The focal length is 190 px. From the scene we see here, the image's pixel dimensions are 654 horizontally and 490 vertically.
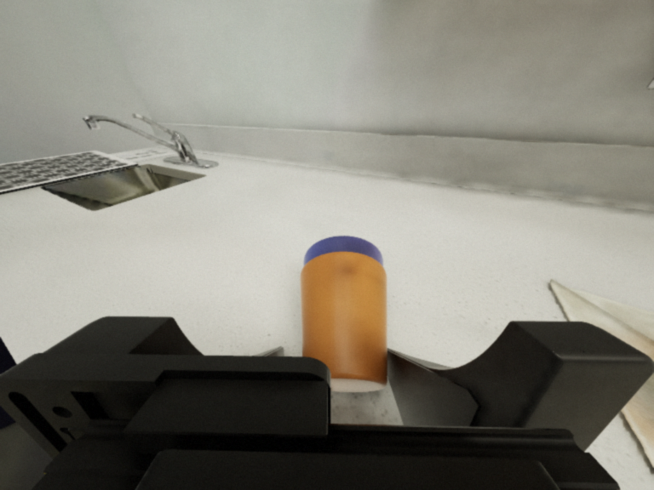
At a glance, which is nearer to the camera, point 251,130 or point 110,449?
point 110,449

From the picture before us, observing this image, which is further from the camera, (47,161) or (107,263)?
(47,161)

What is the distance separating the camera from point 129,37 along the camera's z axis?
0.705m

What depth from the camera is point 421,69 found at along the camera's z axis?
0.407 metres

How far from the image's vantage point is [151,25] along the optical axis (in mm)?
638

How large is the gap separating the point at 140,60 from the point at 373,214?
1.102 meters

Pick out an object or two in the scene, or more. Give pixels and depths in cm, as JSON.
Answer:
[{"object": "orange cup", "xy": [337, 303], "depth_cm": 12.6}, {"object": "patterned board", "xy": [12, 177], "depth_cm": 53.2}]

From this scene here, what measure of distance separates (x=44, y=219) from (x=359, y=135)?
68.2cm

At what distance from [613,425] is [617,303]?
0.142 metres

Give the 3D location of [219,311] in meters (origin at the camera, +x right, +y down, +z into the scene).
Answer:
(-0.110, 0.068, 0.196)

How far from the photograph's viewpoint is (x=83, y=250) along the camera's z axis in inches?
11.11

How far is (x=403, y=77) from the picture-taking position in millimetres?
426

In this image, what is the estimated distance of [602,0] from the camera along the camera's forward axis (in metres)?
0.283

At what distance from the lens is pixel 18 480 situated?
2.186ft

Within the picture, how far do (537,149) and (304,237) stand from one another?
49.2cm

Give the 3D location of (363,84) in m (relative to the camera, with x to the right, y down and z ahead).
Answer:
(0.087, -0.388, 0.465)

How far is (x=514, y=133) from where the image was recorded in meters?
0.395

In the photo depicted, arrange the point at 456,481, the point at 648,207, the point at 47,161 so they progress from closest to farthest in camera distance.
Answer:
1. the point at 456,481
2. the point at 648,207
3. the point at 47,161
